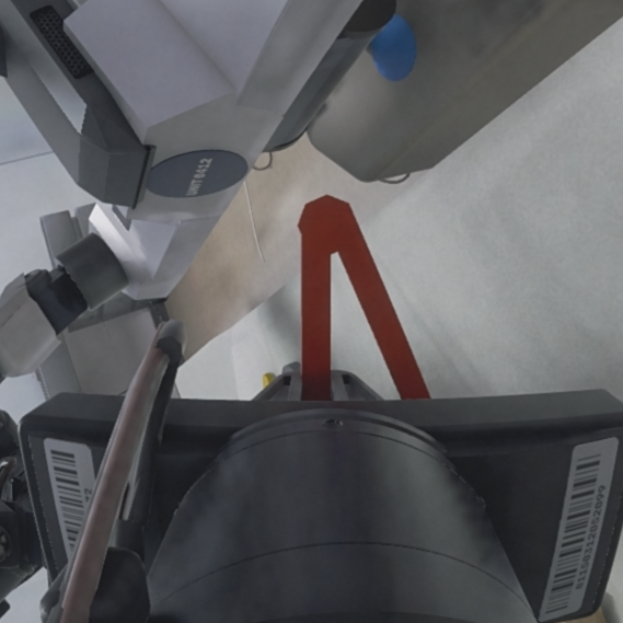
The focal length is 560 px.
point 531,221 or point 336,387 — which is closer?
point 336,387

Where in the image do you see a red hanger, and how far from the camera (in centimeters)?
(321, 228), 16.5 centimeters

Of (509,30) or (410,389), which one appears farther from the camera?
(509,30)

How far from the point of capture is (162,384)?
0.09 metres

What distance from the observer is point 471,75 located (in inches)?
19.24

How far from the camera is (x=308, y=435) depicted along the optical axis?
0.260 ft

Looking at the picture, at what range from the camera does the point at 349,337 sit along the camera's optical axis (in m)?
0.55

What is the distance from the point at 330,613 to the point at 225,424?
55 millimetres

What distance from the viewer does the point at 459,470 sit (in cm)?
8.5

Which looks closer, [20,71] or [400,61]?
[20,71]

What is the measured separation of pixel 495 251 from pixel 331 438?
0.31 meters

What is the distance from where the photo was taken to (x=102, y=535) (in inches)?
1.84

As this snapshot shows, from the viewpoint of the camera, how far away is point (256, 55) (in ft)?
0.90

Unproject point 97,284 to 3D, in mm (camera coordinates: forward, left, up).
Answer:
(642, 257, 30)

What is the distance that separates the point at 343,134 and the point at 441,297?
14.12 inches

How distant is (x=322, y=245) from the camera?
0.546 ft

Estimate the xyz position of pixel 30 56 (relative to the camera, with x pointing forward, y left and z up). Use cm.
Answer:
(32.0, 19.2, 17.0)

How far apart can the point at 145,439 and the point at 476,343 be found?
34.4cm
